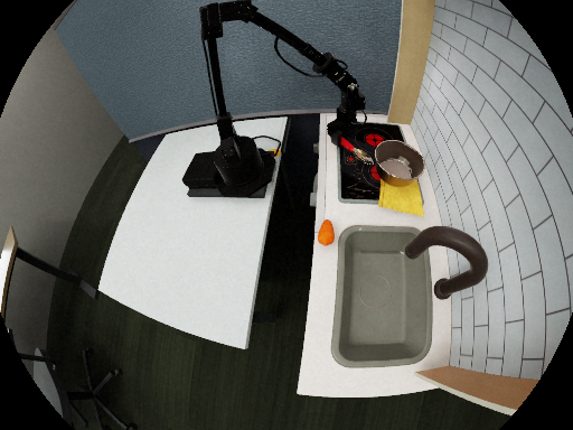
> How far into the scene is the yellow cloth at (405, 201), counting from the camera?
approximately 15.5 in
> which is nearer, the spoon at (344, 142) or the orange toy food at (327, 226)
the orange toy food
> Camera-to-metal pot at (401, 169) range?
approximately 17.0 in
